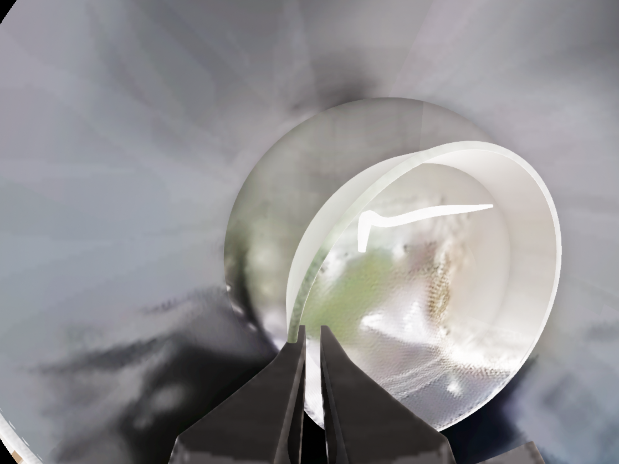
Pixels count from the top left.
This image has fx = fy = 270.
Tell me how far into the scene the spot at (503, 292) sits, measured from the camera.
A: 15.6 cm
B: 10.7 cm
A: 15.6 cm
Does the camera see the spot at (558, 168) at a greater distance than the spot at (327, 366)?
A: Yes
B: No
A: Yes
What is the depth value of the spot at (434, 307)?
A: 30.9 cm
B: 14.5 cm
B: 14.5 cm
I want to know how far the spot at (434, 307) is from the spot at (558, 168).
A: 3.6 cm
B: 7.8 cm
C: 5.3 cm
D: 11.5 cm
D: 11.5 cm
